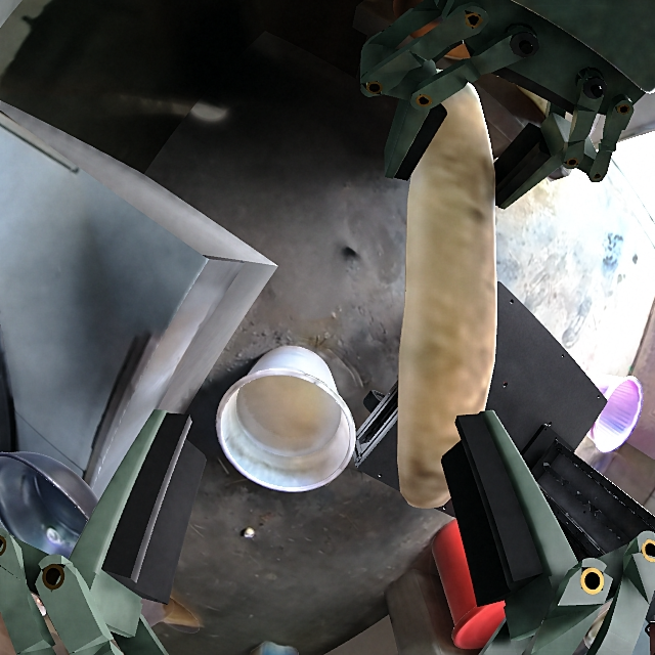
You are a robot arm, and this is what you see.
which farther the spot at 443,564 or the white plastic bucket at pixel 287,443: spot at 443,564
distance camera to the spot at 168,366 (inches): 15.3
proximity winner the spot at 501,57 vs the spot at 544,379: spot at 501,57
